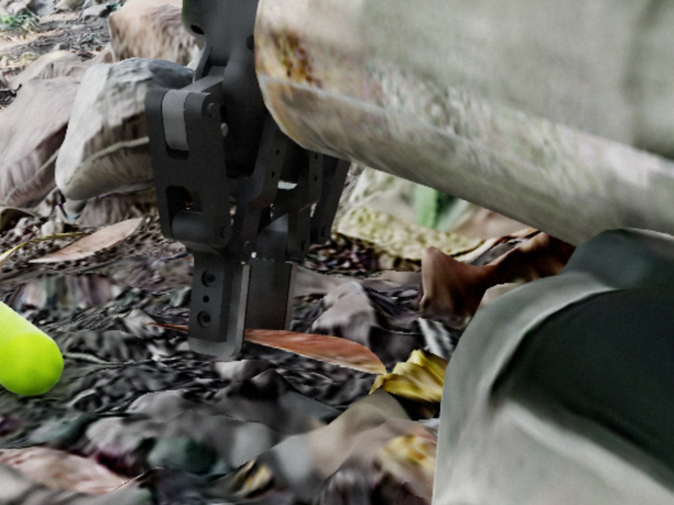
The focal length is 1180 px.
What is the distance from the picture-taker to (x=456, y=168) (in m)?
0.32

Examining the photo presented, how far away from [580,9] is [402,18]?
0.06 m

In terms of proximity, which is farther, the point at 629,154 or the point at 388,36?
the point at 388,36

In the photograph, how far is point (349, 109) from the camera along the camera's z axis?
0.35 meters

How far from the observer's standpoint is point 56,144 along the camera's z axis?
1029 mm

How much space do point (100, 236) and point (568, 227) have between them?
0.61 m

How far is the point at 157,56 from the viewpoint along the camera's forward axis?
1.10 m

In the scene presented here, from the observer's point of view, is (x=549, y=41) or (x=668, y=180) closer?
(x=668, y=180)

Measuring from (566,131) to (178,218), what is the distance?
20.7cm

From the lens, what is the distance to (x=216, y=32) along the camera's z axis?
453 mm

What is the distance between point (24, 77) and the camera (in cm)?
171.4

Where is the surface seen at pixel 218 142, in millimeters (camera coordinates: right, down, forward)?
(-43, -40, 436)

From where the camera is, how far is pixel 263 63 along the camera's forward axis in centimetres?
37.1

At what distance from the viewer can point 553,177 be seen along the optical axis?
288 mm

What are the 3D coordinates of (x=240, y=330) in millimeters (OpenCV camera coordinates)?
(-38, 31, 471)

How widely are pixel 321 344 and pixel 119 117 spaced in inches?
18.90

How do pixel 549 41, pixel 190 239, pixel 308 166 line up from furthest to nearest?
pixel 308 166
pixel 190 239
pixel 549 41
